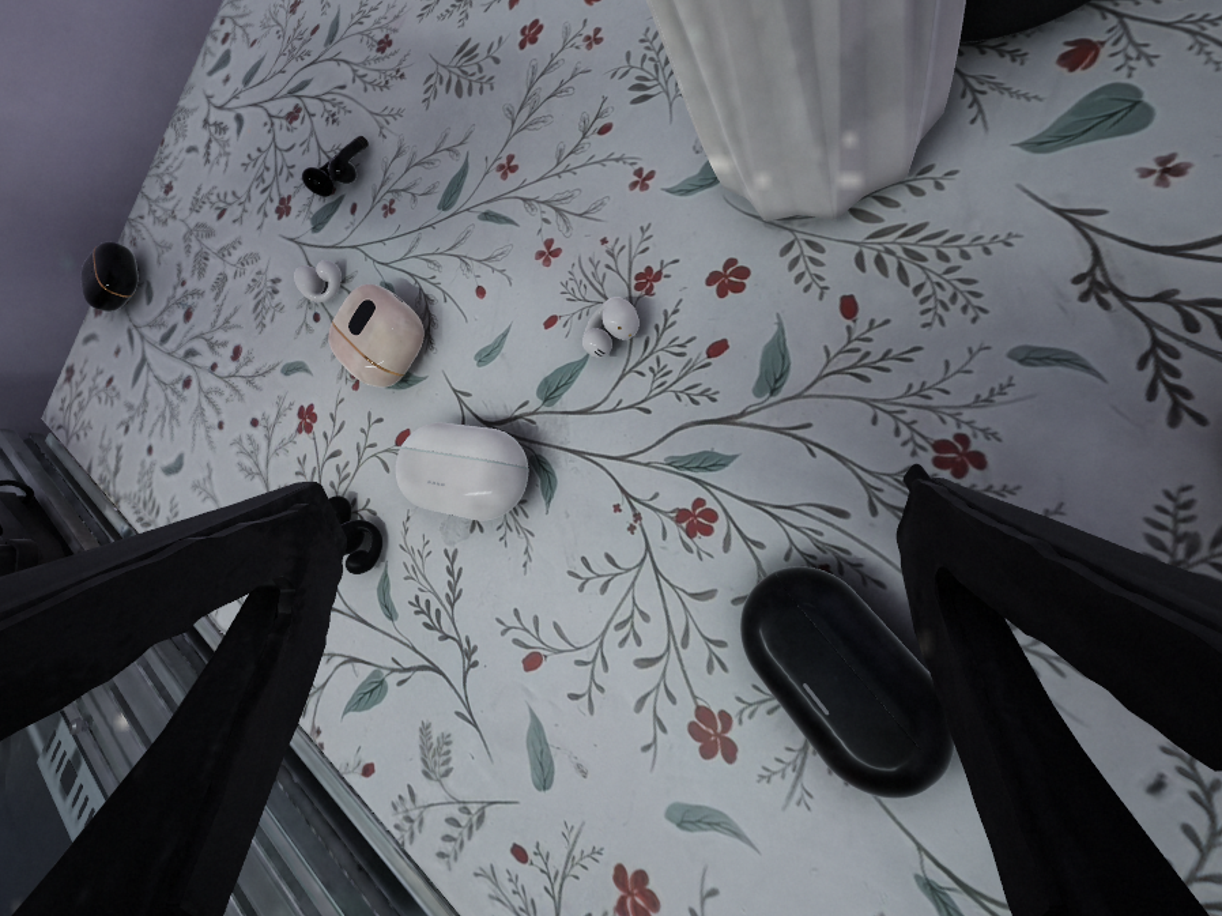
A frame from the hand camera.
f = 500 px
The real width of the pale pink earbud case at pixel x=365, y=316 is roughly 1.9 inches.
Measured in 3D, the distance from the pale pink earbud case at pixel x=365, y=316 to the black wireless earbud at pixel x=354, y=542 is 4.4 inches.
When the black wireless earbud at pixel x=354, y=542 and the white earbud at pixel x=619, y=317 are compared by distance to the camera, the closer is the white earbud.
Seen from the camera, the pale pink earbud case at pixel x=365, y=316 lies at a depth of 9.8 inches.
